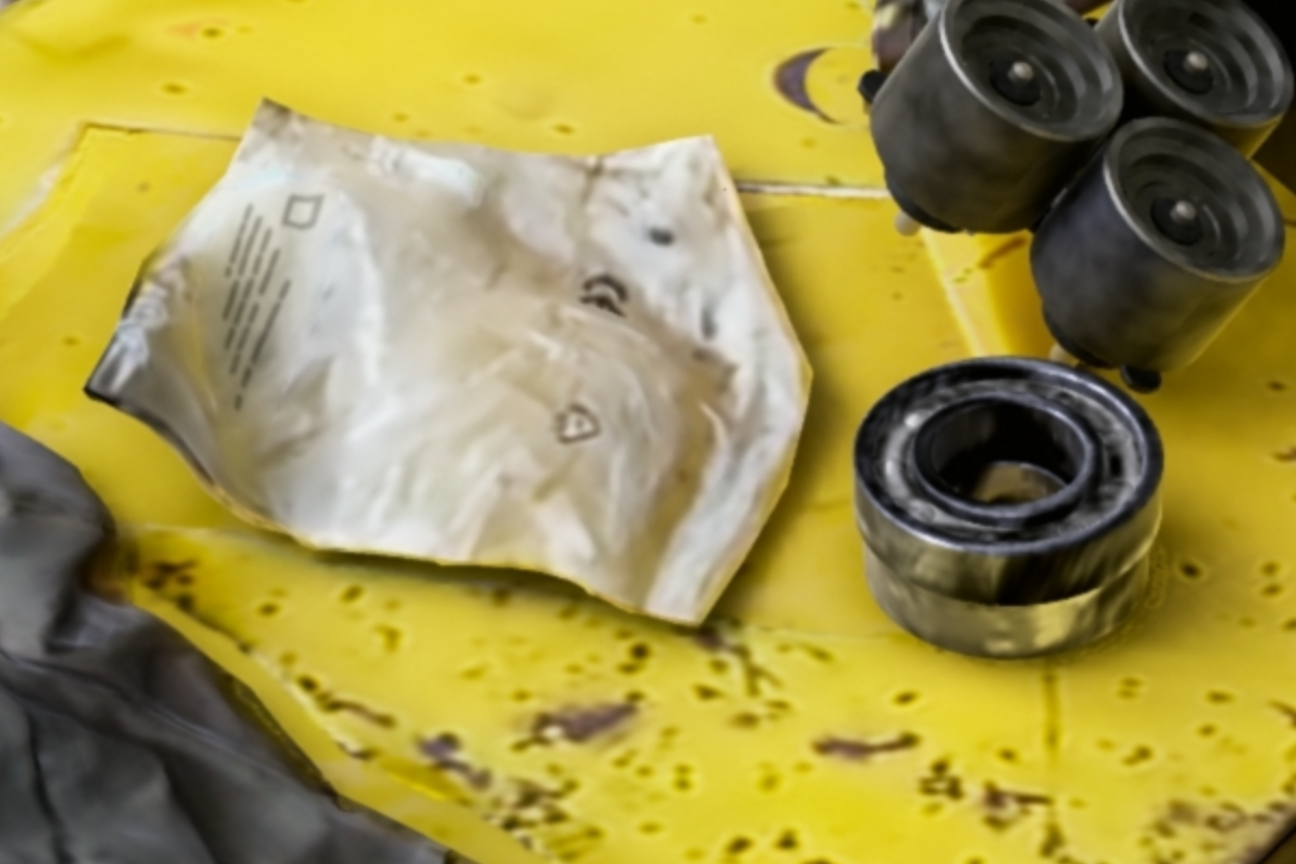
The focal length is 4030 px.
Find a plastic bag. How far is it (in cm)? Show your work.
Position in the image: (618, 447)
Opposite edges: (138, 265), (808, 402)
Apparent size = √((808 - 138)² + (402 - 265)²) = 684 px
Actual size ≈ 13.1 cm
Depth = focal length × actual size / apparent size = 4030 × 13.1 / 684 = 77.2 cm
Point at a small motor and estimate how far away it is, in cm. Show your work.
Position in the image: (989, 100)
Opposite edges: (895, 203), (1089, 23)
Apparent size = √((1089 - 895)² + (203 - 23)²) = 265 px
Actual size ≈ 4.9 cm
Depth = focal length × actual size / apparent size = 4030 × 4.9 / 265 = 74.5 cm
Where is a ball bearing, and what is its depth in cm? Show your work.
Position in the image: (902, 455)
Opposite edges: (853, 480), (1163, 480)
Apparent size = 1163 - 853 = 310 px
Actual size ≈ 5.4 cm
Depth = focal length × actual size / apparent size = 4030 × 5.4 / 310 = 70.2 cm
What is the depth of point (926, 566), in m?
0.693
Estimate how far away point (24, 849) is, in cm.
66.7
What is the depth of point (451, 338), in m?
0.761
